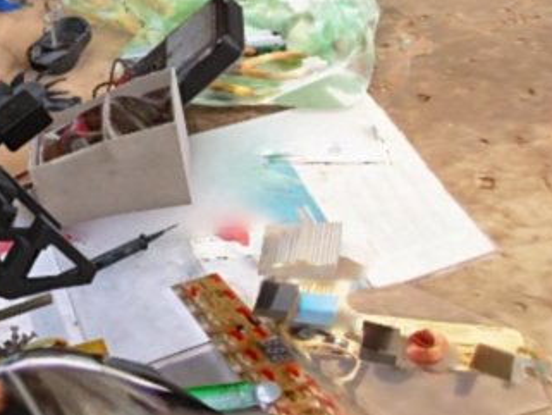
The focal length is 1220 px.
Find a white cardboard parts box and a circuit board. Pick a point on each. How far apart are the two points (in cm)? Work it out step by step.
White cardboard parts box: at (88, 143), depth ≈ 118.0 cm
Circuit board: at (241, 338), depth ≈ 109.7 cm
Difference in the image plane ≈ 23.0 cm
Depth difference = 118.0 - 109.7 = 8.3 cm
Distance = sqrt(difference in the image plane^2 + depth difference^2) = sqrt(23.0^2 + 8.3^2) = 24.5 cm
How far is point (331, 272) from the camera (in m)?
1.147
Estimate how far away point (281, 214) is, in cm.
123.3
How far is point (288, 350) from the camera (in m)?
1.081
